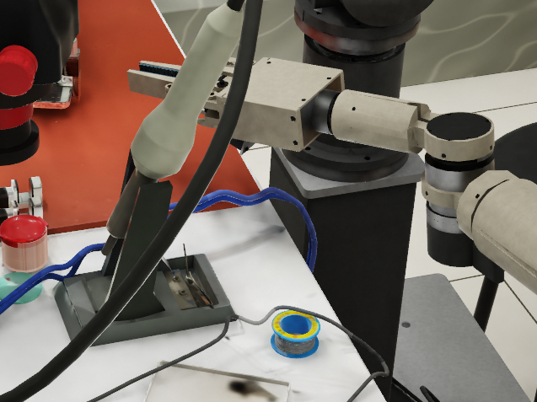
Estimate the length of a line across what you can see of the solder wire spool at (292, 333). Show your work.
Physical size: about 3.5 cm
Opposite edges: (274, 332), (316, 336)
Apparent size = sqrt((316 - 274)^2 + (336 - 332)^2) = 42 px
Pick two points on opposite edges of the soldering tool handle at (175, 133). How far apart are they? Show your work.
Physical size: about 4.3 cm
Opposite edges: (145, 117), (193, 142)
Apparent size = sqrt((193 - 145)^2 + (142 - 117)^2) = 54 px
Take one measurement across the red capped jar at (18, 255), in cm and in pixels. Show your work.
Physical size: about 4.1 cm
Opposite edges: (2, 260), (47, 248)
Apparent size = sqrt((47 - 2)^2 + (260 - 248)^2) = 47 px
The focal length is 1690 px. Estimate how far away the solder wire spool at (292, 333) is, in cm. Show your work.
Distance from the camera = focal length * physical size / apparent size = 1690 * 3.5 / 42 = 140.8 cm
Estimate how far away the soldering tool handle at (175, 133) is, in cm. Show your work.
Distance from the camera = focal length * physical size / apparent size = 1690 * 4.3 / 54 = 134.6 cm
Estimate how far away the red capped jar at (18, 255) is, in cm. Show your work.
Distance from the camera = focal length * physical size / apparent size = 1690 * 4.1 / 47 = 147.4 cm
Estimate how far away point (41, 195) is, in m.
1.53
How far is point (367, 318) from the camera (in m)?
1.82
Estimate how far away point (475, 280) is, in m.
2.73
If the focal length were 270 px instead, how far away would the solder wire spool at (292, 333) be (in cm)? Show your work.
Distance from the camera = focal length * physical size / apparent size = 270 * 3.5 / 42 = 22.5 cm
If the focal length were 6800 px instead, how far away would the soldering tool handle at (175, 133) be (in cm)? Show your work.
Distance from the camera = focal length * physical size / apparent size = 6800 * 4.3 / 54 = 541.5 cm
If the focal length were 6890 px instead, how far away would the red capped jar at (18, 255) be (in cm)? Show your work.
Distance from the camera = focal length * physical size / apparent size = 6890 * 4.1 / 47 = 601.0 cm
